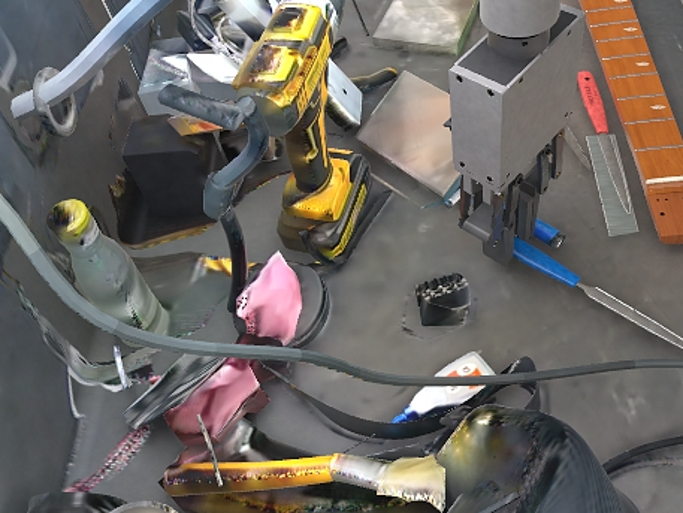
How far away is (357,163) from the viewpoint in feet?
2.295

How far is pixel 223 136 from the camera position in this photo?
0.732m

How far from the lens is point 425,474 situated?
50.0cm

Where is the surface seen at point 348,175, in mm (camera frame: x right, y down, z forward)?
(7, -75, 684)

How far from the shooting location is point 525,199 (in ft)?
1.950

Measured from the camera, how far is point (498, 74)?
44.9 centimetres

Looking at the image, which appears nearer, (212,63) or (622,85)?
(622,85)

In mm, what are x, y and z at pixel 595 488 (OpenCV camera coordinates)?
(142, 130, 427)

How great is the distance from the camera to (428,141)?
2.329 ft

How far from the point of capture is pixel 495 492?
18.27 inches

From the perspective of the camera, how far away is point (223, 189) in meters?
0.516

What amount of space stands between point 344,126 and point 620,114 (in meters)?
0.266

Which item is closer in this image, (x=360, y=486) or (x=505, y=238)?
(x=360, y=486)

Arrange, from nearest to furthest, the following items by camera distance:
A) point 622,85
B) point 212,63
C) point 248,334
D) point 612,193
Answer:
point 248,334
point 612,193
point 622,85
point 212,63

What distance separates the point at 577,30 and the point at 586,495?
0.282 meters

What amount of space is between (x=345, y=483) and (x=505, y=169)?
0.247 metres

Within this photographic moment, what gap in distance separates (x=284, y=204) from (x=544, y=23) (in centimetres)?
30.2
